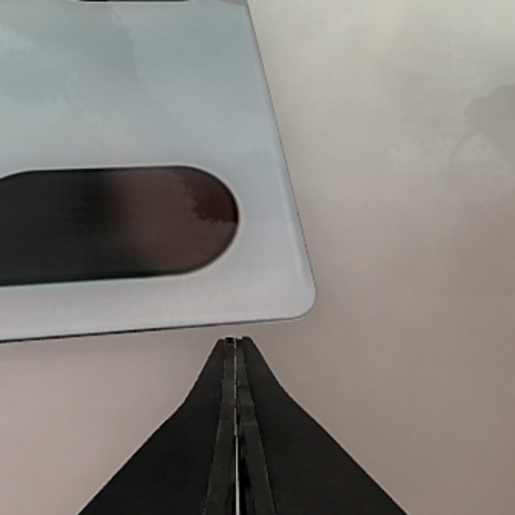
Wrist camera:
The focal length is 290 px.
[INFO] finger alignment to the surface at [181, 160]: 2.1 cm to the left; 5.6 cm up
[INFO] Image vertical correction to aim the gripper at the bathroom scale near [32, 85]: Up
[INFO] side shift to align with the bathroom scale near [32, 85]: 9.5 cm to the left
[INFO] forward gap from the fingertips along the tool axis to the bathroom scale near [32, 85]: 7.8 cm
[INFO] the surface at [181, 160] depth: 11.6 cm
